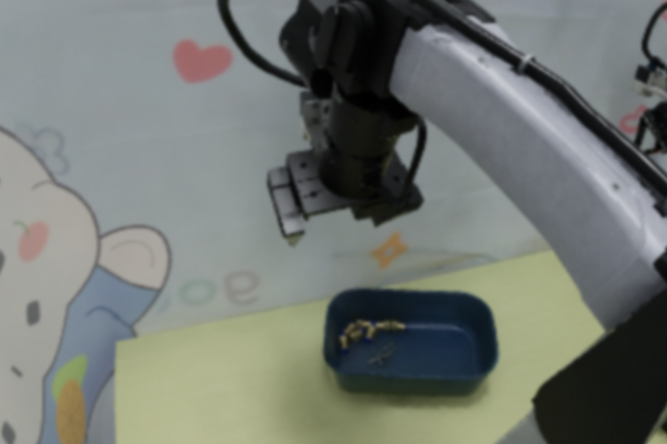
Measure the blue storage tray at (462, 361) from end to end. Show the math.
Physical span ≈ 25.1 cm
Edges: (324, 340), (497, 345)
Span in pixels = sqrt((497 - 324)^2 + (345 - 340)^2) = 173 px
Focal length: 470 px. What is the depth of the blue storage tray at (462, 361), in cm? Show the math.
Distance = focal length * physical span / span in pixels = 470 * 25.1 / 173 = 68.2 cm
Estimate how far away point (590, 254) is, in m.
0.197
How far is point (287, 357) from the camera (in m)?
0.706
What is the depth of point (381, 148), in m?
0.338
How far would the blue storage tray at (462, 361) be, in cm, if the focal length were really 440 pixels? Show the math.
Distance = focal length * physical span / span in pixels = 440 * 25.1 / 173 = 63.8 cm
